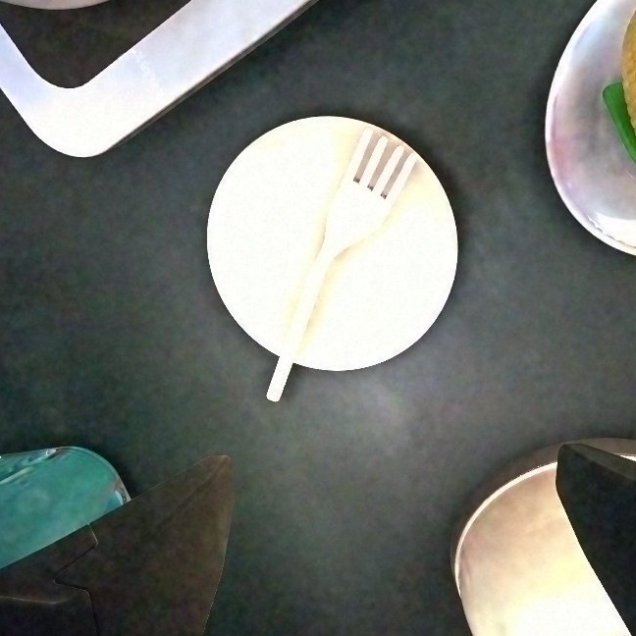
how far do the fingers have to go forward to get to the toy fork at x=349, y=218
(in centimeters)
11.1 cm forward.

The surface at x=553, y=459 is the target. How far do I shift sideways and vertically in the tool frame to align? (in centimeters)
To center the surface at x=553, y=459 on the tool axis, the gripper moves 8.0 cm to the right and 5.2 cm down.

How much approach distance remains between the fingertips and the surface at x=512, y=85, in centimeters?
That'd be 10.5 cm.

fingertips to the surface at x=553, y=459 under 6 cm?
Nope.

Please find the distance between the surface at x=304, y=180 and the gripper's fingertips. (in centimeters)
The fingertips are 13.5 cm from the surface at x=304, y=180.

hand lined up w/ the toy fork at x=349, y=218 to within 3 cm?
Nope.

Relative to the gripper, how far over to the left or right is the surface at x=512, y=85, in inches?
It's 2.0 in to the right.

